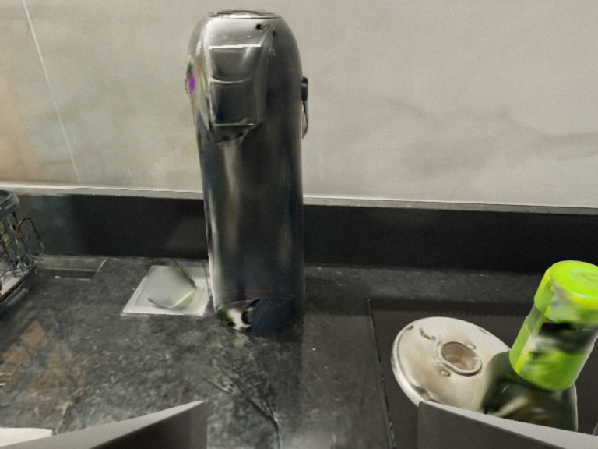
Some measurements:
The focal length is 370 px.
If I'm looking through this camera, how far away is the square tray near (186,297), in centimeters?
About 47.2 centimeters from the camera.
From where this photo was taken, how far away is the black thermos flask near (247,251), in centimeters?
The camera is 37.5 centimeters from the black thermos flask near (247,251).
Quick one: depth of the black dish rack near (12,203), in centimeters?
It's about 46.3 centimeters away.
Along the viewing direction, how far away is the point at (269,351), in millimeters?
Approximately 404 millimeters.
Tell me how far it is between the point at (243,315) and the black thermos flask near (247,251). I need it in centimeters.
The distance is about 8.4 centimeters.
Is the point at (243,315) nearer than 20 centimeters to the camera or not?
no
